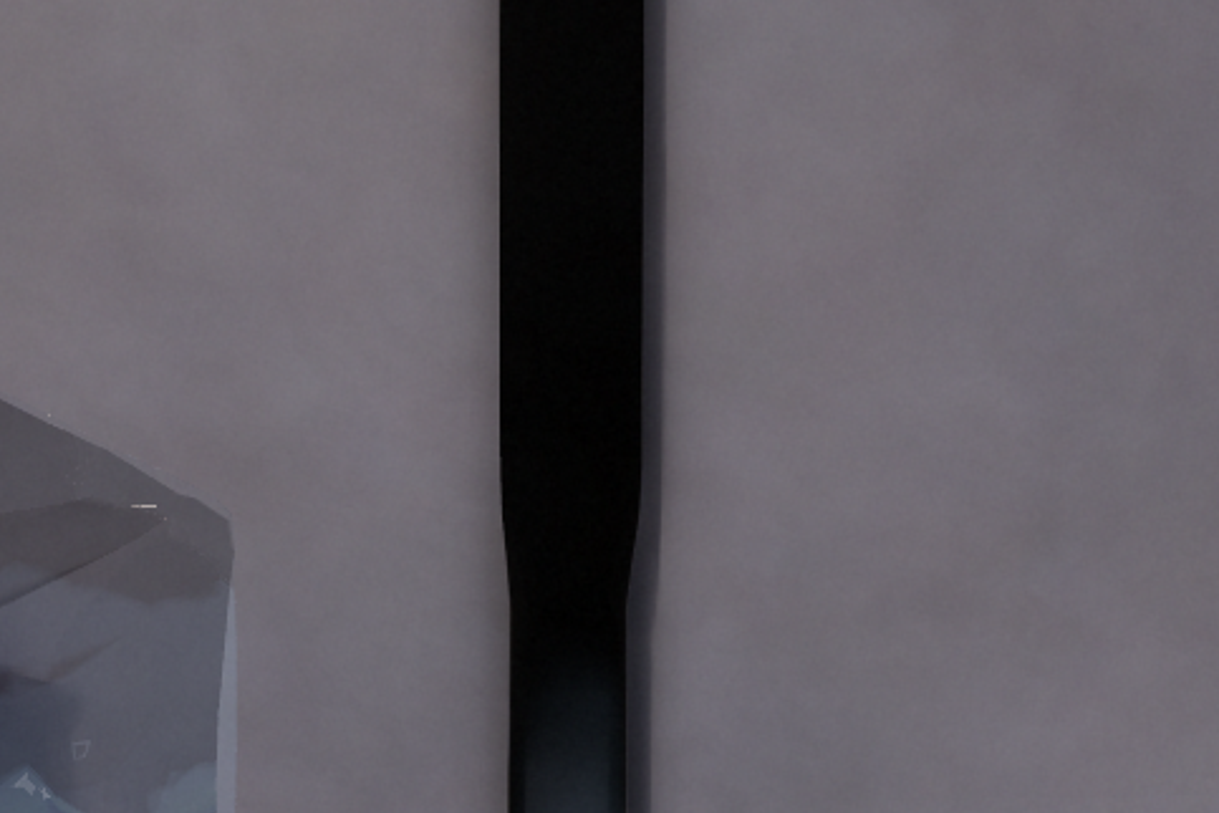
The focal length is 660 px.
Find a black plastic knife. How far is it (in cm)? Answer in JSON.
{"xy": [556, 266], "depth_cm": 7.6}
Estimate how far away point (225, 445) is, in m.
0.081
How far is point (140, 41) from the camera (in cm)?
7.6
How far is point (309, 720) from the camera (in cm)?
8.6
